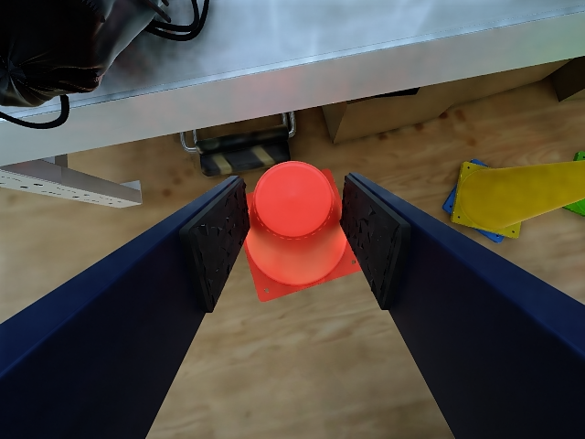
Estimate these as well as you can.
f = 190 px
Quick one: how much further out is pixel (x=316, y=100) than pixel (x=233, y=93) (millimetres)? Just the number.
29
Quick one: how much further out is pixel (x=370, y=142) than the yellow cone at pixel (x=545, y=187) (millimetres)? Just the number.
140
Quick one: how much further out is the striped padded cylinder at pixel (x=218, y=152) than pixel (x=231, y=25) (millimetres)? Just the number.
217
Please report the distance between the lens and pixel (x=531, y=194). Report lengths in millimetres. Just the number.
291
What's the distance to pixel (x=395, y=148) from the camera position (millimetres)? Just the number.
414
What's the camera's distance to pixel (x=360, y=409) (millimetres)? Just the number.
359
Estimate how far the yellow cone at pixel (x=545, y=187) lies from the striped padded cylinder at pixel (x=218, y=152) in the physical scene. Report lengths in millimetres. Just the number.
527
Distance from pixel (x=316, y=100) to pixel (x=531, y=194) (millimetres)? Just the number.
357
